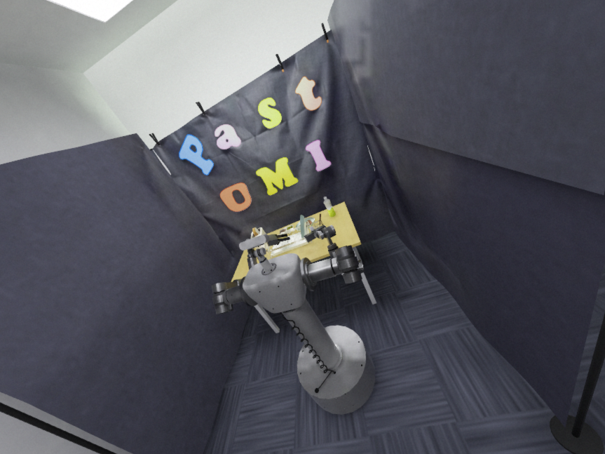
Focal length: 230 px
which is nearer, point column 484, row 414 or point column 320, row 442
Point column 484, row 414.
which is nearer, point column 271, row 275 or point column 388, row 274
Point column 271, row 275.
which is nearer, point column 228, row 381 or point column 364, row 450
Point column 364, row 450.
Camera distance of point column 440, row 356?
About 1.50 m.
